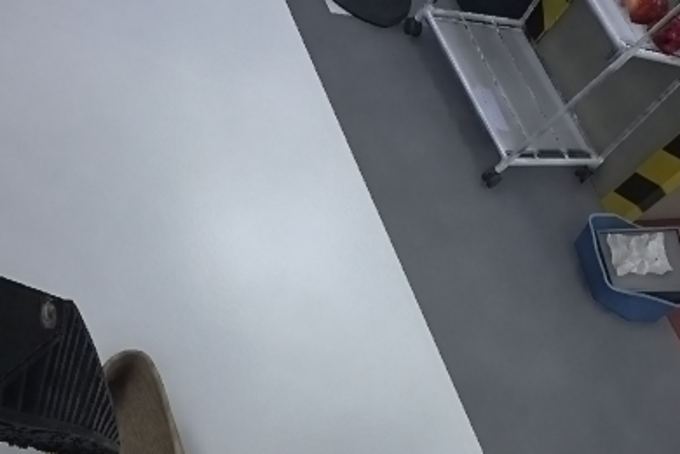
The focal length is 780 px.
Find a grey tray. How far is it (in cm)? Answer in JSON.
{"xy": [666, 292], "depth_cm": 202.1}
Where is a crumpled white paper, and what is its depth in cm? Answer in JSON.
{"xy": [639, 262], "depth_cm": 204.4}
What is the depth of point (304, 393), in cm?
50.3
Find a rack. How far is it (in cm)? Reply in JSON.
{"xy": [510, 130], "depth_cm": 207.5}
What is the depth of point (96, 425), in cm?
17.7
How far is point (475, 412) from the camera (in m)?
1.631
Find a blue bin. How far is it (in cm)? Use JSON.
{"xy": [600, 290], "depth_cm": 198.6}
